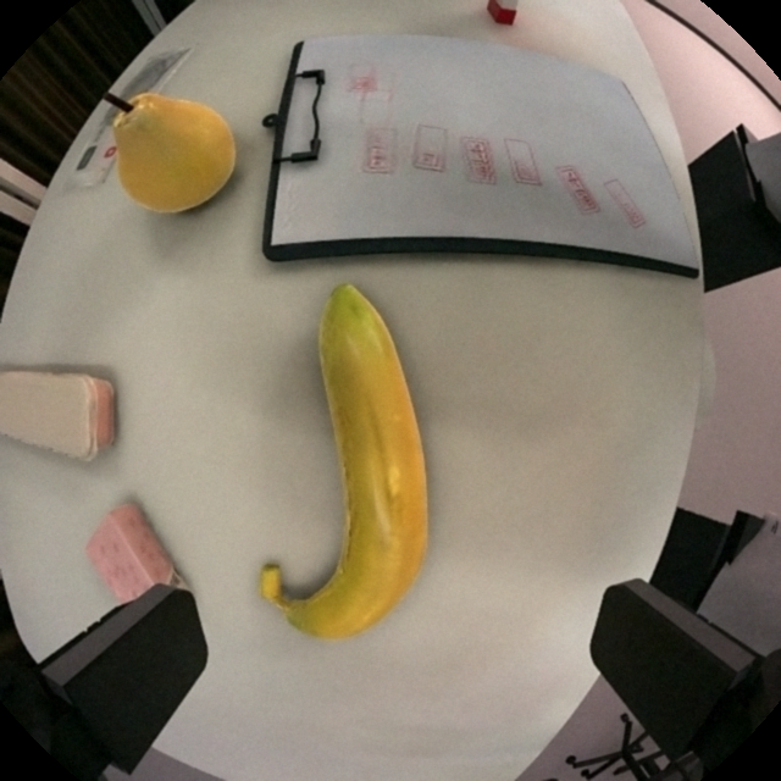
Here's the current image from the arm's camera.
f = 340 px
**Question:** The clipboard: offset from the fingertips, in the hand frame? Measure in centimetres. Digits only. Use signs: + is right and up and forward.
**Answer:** 5.0, 18.8, 10.8

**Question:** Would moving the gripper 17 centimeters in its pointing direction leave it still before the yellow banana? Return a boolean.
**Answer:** False

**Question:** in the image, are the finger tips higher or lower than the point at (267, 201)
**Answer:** Lower

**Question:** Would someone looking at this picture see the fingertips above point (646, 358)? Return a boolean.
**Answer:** False

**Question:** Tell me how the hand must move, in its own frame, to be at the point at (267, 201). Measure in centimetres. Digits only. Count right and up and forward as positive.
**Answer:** -7.3, 16.2, 10.6

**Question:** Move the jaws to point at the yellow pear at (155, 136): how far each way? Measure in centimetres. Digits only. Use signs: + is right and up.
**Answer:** -11.4, 17.2

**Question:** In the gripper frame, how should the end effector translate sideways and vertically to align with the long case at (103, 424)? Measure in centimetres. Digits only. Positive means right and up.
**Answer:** -17.8, 3.2

